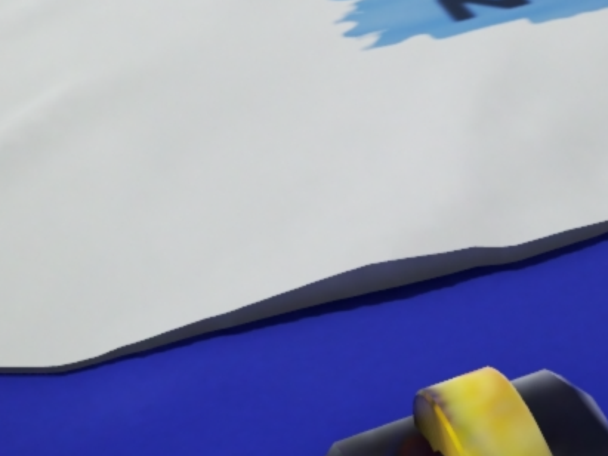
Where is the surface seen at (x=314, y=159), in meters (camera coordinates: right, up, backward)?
(0.003, 0.018, -0.416)

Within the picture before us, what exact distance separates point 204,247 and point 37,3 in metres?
0.18

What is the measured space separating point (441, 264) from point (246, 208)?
0.206ft

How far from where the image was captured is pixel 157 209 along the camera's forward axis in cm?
41.0

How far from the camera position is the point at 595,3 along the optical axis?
0.46m

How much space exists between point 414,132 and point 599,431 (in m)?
0.17

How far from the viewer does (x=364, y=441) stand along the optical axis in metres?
0.27

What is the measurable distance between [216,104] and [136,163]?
0.116ft

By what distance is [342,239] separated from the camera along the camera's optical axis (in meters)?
0.38

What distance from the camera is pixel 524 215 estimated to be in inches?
14.68

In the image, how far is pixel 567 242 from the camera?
0.37 m

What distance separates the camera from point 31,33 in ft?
1.70

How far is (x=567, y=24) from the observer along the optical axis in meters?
0.45

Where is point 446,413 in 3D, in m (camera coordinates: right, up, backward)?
(0.022, -0.029, -0.241)

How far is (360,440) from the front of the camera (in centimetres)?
26.9

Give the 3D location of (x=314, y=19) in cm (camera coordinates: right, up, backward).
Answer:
(0.3, 6.6, -48.8)
